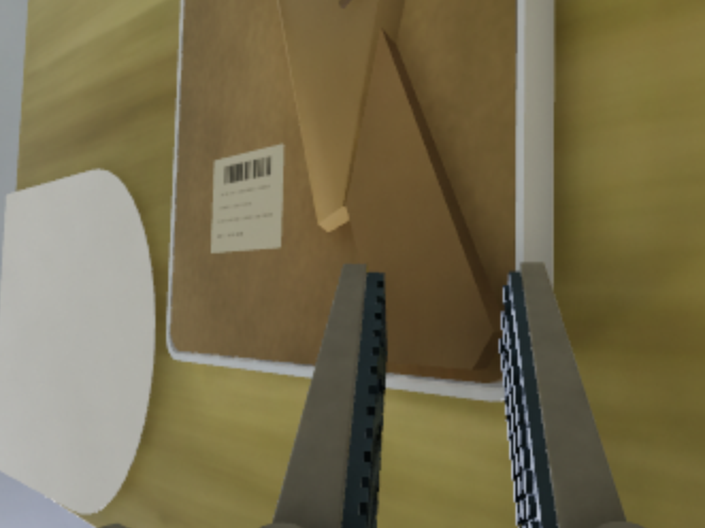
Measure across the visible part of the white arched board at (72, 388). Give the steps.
Actual span ≈ 14.9 cm
Edge pixels: (65, 506), (86, 172)
Apparent span = √((86 - 65)² + (506 - 172)²) = 335 px
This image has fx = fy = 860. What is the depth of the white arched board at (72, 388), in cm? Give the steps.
Depth = focal length · actual span / apparent span = 860 · 14.9 / 335 = 38.3 cm
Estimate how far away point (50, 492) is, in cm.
39.7
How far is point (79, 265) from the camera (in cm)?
38.9
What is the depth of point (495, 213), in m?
0.181
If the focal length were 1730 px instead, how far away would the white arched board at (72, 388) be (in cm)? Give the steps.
Depth = focal length · actual span / apparent span = 1730 · 14.9 / 335 = 76.9 cm
